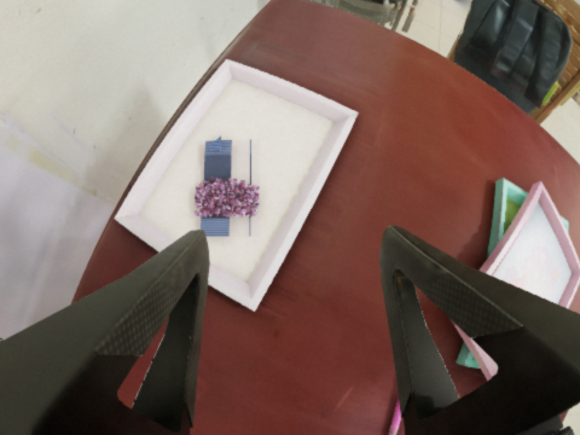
| pixel column 40, row 332 observed depth | 1 in |
| more remote of pixel column 558, row 172 and pixel column 206, row 266 | pixel column 558, row 172 |
| pixel column 215, row 64-pixel column 471, row 341 closer to camera | pixel column 471, row 341 |
| distance camera to pixel column 392, row 69 | 10 in |
| viewer distance to pixel column 305, row 76 | 9 in |
| pixel column 471, row 341 to pixel column 305, row 76 straight line | 11 in |
| true distance pixel column 206, row 266 to pixel column 392, row 69 | 11 in |
